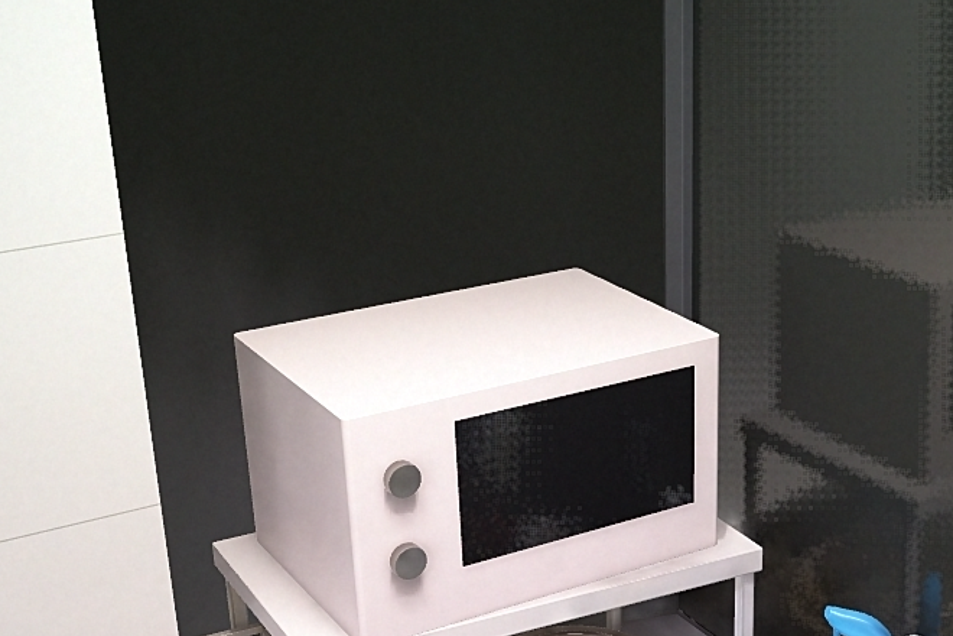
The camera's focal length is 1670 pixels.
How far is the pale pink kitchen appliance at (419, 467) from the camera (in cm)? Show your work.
Physical span ≈ 58.5 cm
Endpoints: (252, 500), (717, 411)
Apparent span = √((717 − 252)² + (500 − 411)²) = 473 px
Distance = focal length × physical span ÷ apparent span = 1670 × 58.5 ÷ 473 = 206.5 cm
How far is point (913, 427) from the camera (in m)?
2.00
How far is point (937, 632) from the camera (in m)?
2.04
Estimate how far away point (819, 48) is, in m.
1.99
